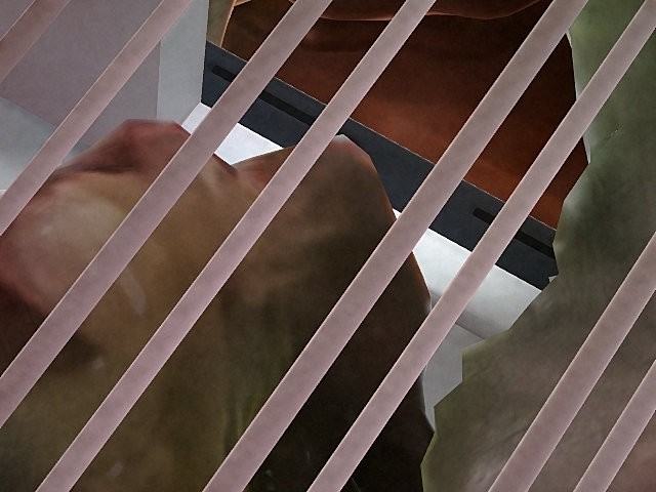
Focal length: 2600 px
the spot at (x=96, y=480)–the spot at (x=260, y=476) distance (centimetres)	8.5
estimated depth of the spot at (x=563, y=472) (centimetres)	60.5
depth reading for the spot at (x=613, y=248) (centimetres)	62.0
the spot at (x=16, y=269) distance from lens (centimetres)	65.9
